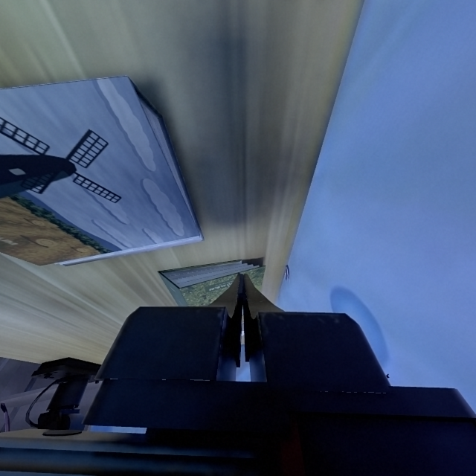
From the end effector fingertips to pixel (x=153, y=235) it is 10.2 cm.
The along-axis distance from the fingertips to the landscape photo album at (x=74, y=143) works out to 1.5 cm.
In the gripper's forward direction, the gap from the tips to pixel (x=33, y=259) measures 1.2 cm.
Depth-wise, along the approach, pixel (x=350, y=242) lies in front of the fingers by 0.6 cm.
